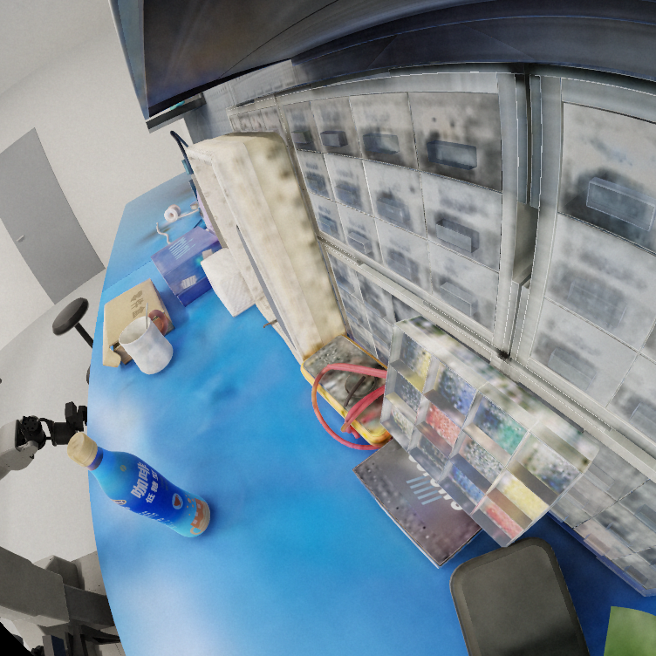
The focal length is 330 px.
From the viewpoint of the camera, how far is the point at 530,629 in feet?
0.494

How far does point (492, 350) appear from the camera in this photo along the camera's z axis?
0.221 meters

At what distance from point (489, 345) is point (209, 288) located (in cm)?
70.9

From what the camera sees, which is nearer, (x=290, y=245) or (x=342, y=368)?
(x=290, y=245)

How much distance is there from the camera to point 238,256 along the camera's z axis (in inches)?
23.41

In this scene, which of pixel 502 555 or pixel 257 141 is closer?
pixel 502 555

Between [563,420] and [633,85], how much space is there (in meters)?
0.199

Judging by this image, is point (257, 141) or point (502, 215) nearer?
point (502, 215)

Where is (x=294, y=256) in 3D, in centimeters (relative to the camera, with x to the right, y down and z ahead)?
(-4.1, -8.6, 38.9)

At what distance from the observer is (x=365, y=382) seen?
1.346 ft

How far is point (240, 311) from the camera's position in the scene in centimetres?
67.5

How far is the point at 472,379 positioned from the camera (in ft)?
0.710

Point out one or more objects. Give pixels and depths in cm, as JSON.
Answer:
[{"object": "white mug", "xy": [148, 351], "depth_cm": 57.5}, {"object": "blue drink bottle", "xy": [187, 521], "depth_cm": 33.4}, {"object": "clear assortment box", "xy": [509, 483], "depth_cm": 19.9}, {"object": "yellow multimeter", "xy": [352, 380], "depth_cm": 41.8}]

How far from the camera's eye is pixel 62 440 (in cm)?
60.6

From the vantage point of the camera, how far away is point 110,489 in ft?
0.839

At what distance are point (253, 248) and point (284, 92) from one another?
6.69 inches

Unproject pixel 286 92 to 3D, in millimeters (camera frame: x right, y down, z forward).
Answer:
(-45, -223, 259)

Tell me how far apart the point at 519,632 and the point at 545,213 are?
0.308 meters
